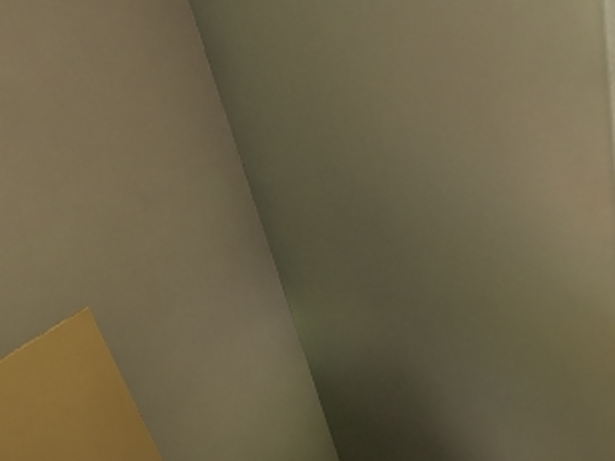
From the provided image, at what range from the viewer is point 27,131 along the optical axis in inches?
46.44

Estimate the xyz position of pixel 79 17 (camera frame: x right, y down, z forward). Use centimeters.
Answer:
(-37.7, -35.1, 120.1)

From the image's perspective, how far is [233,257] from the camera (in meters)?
1.50

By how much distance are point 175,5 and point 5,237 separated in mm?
505

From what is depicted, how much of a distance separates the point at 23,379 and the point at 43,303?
0.441 ft

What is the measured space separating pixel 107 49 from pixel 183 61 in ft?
0.49

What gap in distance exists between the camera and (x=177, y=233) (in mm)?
1401

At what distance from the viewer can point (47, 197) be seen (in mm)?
1221

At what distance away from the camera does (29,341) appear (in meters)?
1.24

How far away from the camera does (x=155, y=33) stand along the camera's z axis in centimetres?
129.4

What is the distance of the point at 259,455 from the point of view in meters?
1.66

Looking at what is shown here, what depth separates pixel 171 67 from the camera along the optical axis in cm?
132.7

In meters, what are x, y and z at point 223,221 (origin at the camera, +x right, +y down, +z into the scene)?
(-0.171, -0.018, 1.467)

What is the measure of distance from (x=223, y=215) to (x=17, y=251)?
41.1 centimetres

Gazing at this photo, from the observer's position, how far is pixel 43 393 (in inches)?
50.10

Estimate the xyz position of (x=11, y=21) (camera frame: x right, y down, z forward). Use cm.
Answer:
(-46.1, -32.5, 113.3)
